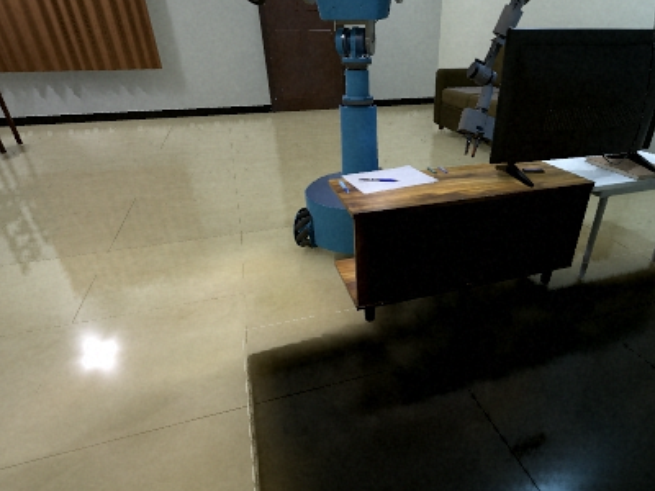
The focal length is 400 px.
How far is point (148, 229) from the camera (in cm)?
215.1
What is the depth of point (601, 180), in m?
1.523
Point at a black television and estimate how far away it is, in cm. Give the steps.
Position in the image: (560, 107)
Opposite edges: (588, 28), (588, 156)
Size in the image = 156 - 28 = 128 px
Real size: about 42.8 cm
Depth = focal length * real size / size in the image = 400 * 42.8 / 128 = 133.8 cm
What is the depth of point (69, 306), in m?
1.544
